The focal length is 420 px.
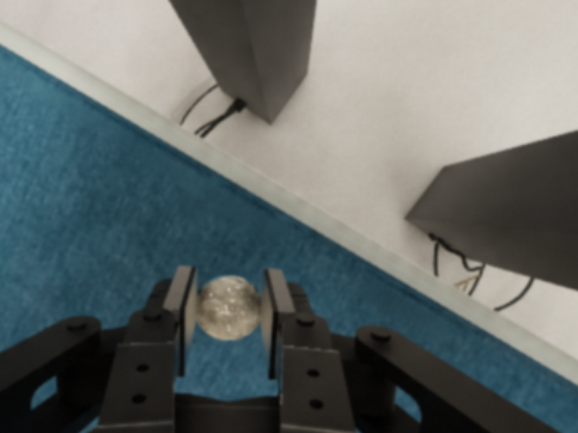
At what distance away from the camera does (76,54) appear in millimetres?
955

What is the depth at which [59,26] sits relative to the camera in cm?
95.3

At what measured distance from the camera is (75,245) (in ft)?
0.70

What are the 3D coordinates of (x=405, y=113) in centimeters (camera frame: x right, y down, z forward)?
(24.8, -22.8, 96.1)

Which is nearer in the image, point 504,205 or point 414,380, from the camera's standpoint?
point 414,380

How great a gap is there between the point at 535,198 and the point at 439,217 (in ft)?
0.82

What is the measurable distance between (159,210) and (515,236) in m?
0.46

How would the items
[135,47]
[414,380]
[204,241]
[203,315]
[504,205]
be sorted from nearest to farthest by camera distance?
[414,380], [203,315], [204,241], [504,205], [135,47]

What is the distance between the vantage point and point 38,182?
0.21m

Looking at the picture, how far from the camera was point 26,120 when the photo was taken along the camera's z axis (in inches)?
8.39

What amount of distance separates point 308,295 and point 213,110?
2.690 feet

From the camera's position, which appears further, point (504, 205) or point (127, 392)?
point (504, 205)

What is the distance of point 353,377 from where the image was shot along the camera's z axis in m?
0.11

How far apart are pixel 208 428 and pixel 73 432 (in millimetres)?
45

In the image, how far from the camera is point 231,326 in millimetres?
158

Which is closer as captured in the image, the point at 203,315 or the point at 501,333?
the point at 203,315

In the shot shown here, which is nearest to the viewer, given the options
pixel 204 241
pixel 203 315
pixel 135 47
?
pixel 203 315

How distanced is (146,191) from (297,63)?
0.63 metres

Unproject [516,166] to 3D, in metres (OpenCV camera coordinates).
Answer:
(0.303, -0.068, 0.616)

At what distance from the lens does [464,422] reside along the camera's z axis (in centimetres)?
8.5

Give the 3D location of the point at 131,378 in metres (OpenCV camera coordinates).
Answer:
(-0.030, 0.030, 0.075)

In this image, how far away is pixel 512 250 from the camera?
60.7 centimetres

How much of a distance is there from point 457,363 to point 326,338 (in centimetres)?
13.6
